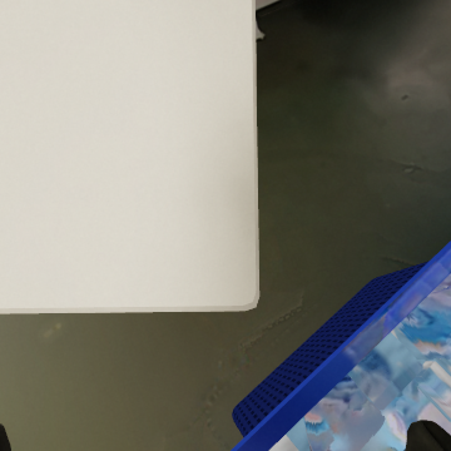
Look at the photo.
Which side would I find the surface at (145, 305) on relative to my fingers, left or right?
left
Please give the three-axis offset from the jaws to the surface at (246, 204). Answer in m. Roughly is fine.
0.01 right / 0.04 up / 0.04 forward
Determine whether the surface at (231, 234) is within 0.025 m of the end-effector fingertips. Write 1 for yes and 0 for no.
0
How much further along its pointing direction must the tool tip go to reach the level of the surface at (145, 305)? Answer in m. Roughly is fine.
0.03
